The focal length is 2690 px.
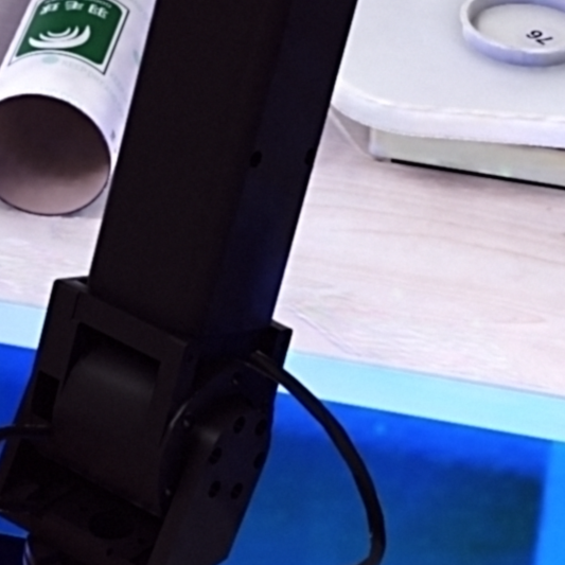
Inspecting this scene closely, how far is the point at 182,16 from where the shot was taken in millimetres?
872

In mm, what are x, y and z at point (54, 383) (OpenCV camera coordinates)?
(-78, 34, 922)

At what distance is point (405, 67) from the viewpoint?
1.276 meters

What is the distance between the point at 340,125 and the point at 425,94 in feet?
0.299

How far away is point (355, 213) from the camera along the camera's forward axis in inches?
50.10

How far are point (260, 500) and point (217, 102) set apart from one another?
0.647 metres

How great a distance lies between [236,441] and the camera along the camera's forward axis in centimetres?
89.8

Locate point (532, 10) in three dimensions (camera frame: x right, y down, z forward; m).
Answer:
(0.123, -0.134, 1.326)

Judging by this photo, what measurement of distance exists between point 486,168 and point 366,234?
0.259ft

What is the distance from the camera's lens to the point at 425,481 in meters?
1.453

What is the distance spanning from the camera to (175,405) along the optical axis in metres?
0.882

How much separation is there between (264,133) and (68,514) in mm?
159

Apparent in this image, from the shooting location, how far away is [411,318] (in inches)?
47.38

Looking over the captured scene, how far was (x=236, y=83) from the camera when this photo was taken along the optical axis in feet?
2.826
